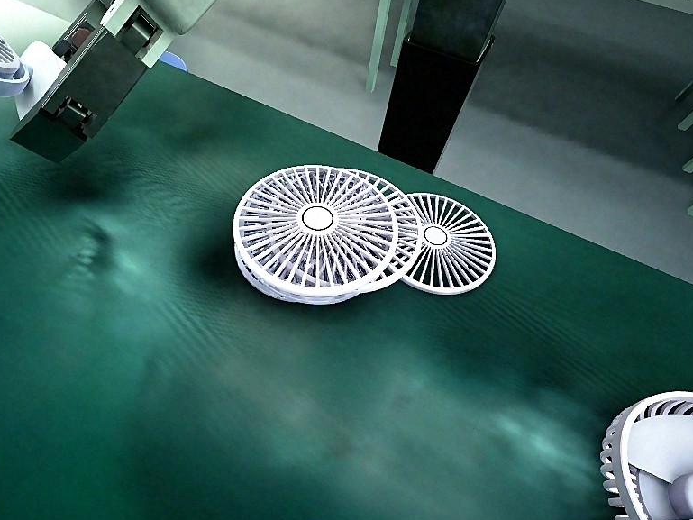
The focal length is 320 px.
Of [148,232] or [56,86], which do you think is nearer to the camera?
[56,86]

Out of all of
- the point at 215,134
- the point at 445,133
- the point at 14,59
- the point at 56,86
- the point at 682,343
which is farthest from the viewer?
the point at 445,133

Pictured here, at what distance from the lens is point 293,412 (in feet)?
0.816

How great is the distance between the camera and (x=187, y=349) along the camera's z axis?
0.873 ft

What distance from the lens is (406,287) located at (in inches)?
12.82

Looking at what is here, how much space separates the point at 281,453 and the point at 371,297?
0.154 m

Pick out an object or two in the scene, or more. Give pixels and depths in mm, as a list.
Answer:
- grille [441, 241]: 354 mm

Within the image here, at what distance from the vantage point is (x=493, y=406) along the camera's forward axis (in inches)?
10.62

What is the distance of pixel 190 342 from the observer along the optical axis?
27.0 cm

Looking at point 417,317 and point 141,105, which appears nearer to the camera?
point 417,317

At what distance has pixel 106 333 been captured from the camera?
0.265 meters

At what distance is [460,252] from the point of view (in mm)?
358

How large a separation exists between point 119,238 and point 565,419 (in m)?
0.449

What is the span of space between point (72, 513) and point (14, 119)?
466 mm

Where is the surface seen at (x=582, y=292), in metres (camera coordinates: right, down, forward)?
(0.253, 0.036, 0.347)

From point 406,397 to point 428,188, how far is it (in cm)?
25.7

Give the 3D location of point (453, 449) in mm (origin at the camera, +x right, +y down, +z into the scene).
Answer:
(85, 150, 248)

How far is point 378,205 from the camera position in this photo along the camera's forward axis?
28.5 centimetres
